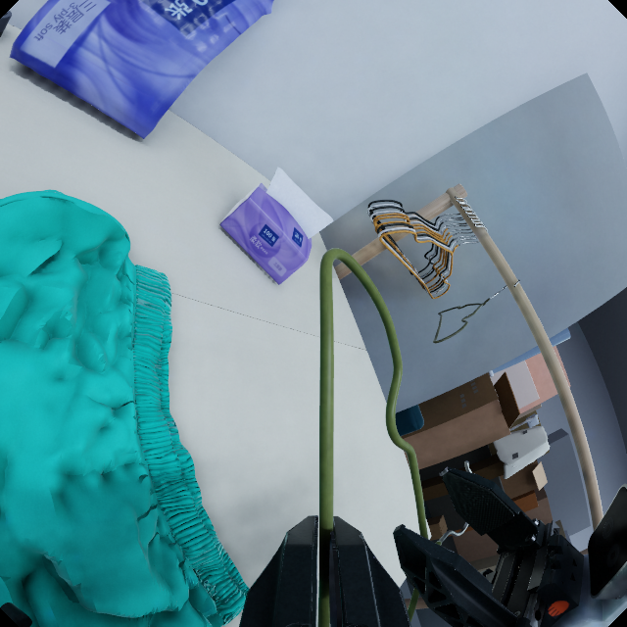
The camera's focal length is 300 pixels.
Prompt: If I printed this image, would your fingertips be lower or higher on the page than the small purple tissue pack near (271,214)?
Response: Lower.

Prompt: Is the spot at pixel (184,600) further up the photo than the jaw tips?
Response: No.

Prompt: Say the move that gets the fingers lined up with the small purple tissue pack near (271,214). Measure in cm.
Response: 5.8 centimetres to the left, then 20.0 centimetres up.

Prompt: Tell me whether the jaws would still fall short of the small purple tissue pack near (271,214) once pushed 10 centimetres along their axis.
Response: Yes.

